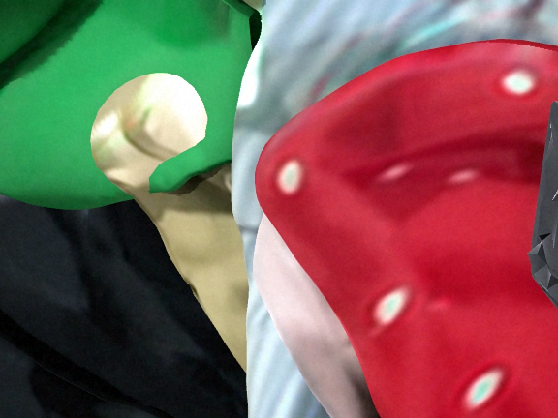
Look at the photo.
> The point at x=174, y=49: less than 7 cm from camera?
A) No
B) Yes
A
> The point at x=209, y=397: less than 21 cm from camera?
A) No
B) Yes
A
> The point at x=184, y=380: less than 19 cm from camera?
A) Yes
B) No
B
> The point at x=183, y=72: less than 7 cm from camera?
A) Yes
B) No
B
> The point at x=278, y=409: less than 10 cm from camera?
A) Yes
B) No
B
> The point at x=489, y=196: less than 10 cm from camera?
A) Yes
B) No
B
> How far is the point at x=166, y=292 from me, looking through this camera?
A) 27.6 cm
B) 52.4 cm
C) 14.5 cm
A
